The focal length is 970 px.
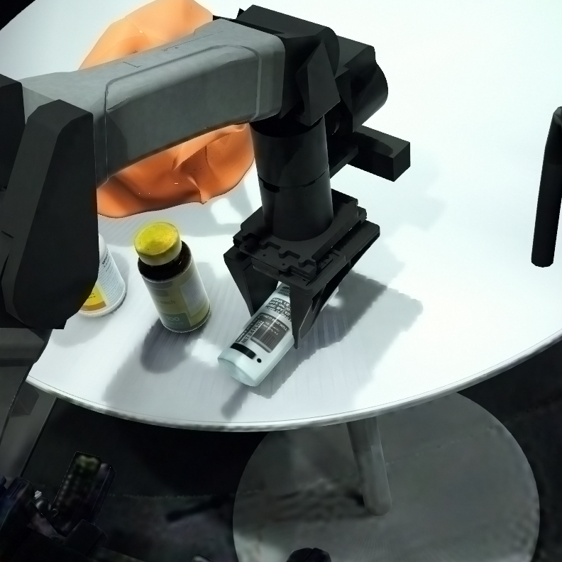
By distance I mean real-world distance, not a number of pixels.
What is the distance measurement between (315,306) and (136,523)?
132.1cm

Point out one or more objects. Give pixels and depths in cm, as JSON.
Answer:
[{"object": "medicine bottle", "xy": [183, 287], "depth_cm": 86.9}]

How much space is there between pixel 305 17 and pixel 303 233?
0.51 m

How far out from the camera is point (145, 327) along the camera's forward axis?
3.045ft

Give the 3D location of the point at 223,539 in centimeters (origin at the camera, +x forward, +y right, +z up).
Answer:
(194.3, -11.6, -51.8)

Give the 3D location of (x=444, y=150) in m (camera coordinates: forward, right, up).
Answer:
(1.012, 0.168, 0.135)

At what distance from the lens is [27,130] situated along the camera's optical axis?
51.5cm

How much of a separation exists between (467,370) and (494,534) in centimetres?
109.3

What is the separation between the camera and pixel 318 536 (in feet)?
6.20

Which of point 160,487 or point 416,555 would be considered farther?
point 160,487

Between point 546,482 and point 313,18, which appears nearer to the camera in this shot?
point 313,18

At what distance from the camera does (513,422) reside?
1.98m

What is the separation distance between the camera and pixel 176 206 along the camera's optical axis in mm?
1030

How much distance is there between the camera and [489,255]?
2.987 ft

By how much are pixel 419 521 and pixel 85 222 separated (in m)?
1.46

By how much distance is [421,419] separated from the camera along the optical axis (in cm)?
201.7

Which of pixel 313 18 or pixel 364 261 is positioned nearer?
pixel 364 261

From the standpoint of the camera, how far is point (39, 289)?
535 millimetres
